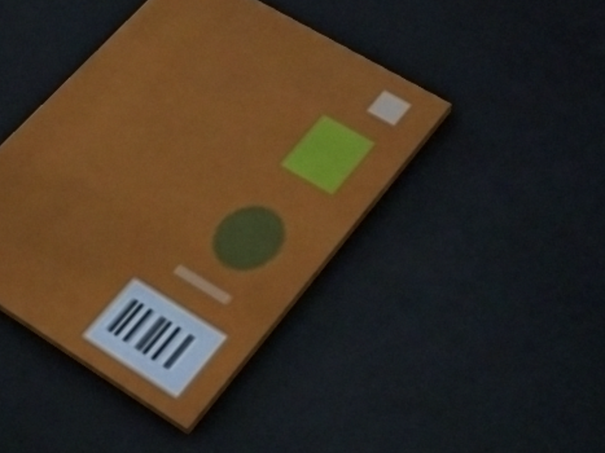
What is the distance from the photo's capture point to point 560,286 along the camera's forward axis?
23.26 inches

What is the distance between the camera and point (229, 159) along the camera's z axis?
2.025 ft

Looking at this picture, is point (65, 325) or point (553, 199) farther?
point (553, 199)

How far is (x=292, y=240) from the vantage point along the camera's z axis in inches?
23.42

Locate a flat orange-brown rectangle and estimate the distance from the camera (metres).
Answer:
(210, 245), 0.593 metres

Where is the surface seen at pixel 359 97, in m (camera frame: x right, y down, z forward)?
(0.026, -0.058, 0.637)

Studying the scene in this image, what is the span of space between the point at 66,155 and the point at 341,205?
0.401 ft

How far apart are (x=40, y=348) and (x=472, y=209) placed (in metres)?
0.192

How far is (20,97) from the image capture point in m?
0.643

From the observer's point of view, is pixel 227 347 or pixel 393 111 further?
pixel 393 111

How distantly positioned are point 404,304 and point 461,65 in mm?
132

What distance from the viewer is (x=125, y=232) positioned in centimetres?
59.6

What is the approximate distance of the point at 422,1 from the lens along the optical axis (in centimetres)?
67.7

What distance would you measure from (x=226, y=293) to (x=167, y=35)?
14.2cm

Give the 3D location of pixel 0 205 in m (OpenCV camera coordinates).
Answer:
(-0.129, -0.009, 0.603)

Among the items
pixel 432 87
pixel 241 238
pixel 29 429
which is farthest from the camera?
pixel 432 87

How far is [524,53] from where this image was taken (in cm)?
66.0

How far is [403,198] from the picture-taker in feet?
2.016
